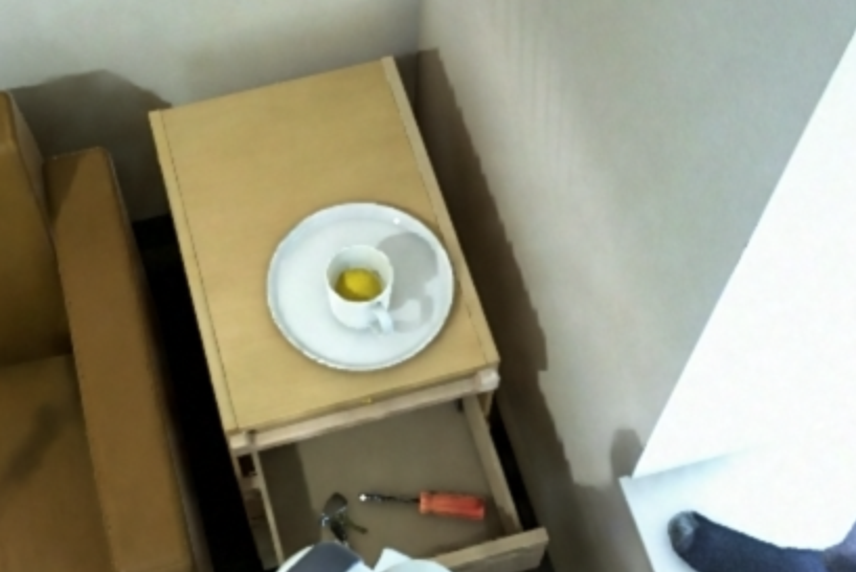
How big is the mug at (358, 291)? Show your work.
Actual size ≈ 11.6 cm
Endpoints: (358, 245), (358, 328)
Size in the image = 328 - 245 = 83 px
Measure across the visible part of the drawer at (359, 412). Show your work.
Actual size ≈ 38.1 cm
Endpoints: (232, 446), (497, 376)
Size in the image = sqrt((497 - 232)^2 + (446 - 376)^2) = 274 px
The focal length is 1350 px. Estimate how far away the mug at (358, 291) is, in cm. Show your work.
Distance from the camera = focal length * actual size / size in the image = 1350 * 11.6 / 83 = 188.7 cm
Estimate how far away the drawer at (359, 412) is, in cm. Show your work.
Distance from the camera = focal length * actual size / size in the image = 1350 * 38.1 / 274 = 187.7 cm
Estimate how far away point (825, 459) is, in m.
1.765
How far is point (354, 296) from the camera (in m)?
1.864
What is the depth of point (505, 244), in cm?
213.9
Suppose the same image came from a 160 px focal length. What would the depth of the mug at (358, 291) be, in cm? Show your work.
Distance from the camera = focal length * actual size / size in the image = 160 * 11.6 / 83 = 22.4 cm
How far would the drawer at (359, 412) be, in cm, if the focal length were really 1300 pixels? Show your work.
Distance from the camera = focal length * actual size / size in the image = 1300 * 38.1 / 274 = 180.8 cm
